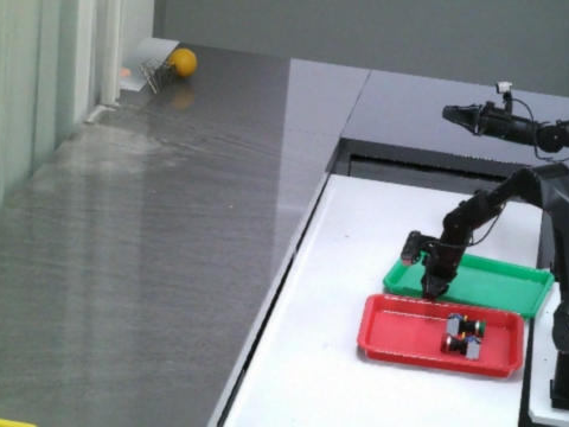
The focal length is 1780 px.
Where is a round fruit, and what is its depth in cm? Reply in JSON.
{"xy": [184, 59], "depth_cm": 444.8}
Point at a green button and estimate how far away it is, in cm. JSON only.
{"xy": [460, 324], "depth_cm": 348.8}
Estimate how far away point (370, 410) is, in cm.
318.4
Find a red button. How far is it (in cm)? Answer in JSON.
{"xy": [458, 344], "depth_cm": 341.0}
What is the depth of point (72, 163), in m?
3.881
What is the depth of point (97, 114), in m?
4.188
